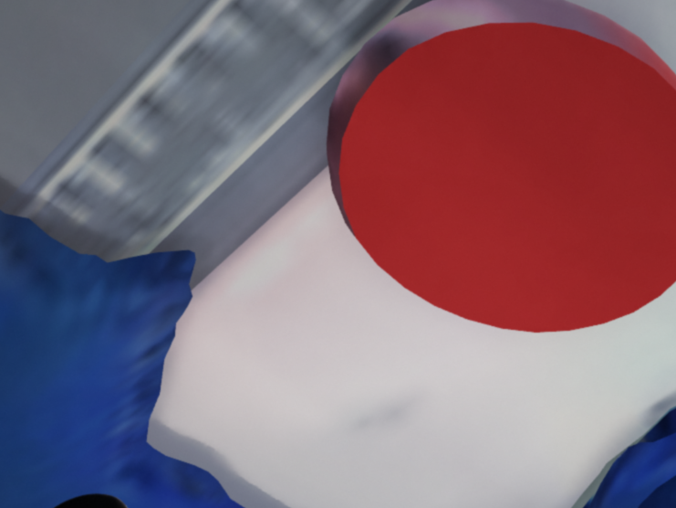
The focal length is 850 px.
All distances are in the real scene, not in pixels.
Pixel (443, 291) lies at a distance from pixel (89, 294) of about 71 mm.
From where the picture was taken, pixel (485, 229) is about 151 mm away.
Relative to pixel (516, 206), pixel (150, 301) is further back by 27 mm.
